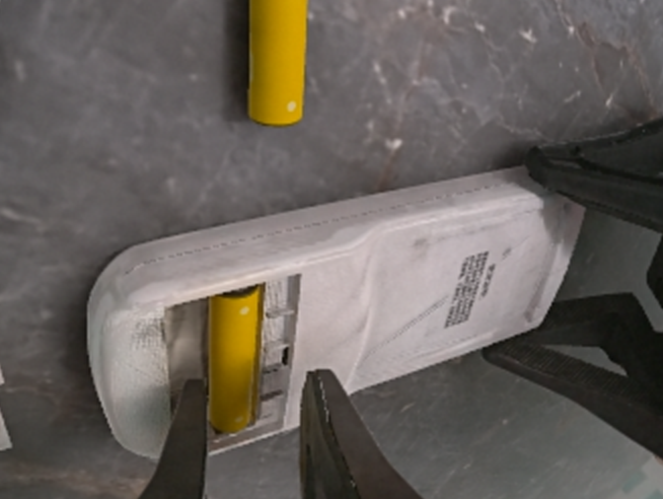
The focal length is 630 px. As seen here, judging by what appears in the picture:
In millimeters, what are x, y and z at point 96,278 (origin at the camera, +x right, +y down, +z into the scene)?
(-48, 6, 122)

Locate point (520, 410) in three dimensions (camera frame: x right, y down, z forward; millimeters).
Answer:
(88, 72, 276)

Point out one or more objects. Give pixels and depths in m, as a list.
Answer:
- yellow battery (276, 5): 0.102 m

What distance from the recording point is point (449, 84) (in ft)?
0.48

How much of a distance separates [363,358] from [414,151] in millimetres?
53

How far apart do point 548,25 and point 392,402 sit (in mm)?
128

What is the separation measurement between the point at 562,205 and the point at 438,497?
0.565 feet

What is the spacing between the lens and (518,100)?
163 millimetres

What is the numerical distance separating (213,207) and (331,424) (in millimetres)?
51

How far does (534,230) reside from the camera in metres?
0.17

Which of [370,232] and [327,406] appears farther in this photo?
[370,232]

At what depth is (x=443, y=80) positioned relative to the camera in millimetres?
145

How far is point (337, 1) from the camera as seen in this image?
119 millimetres

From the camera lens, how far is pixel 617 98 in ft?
0.62

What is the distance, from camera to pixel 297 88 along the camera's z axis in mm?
112

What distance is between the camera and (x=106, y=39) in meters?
0.10

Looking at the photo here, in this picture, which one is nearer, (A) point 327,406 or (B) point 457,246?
(A) point 327,406
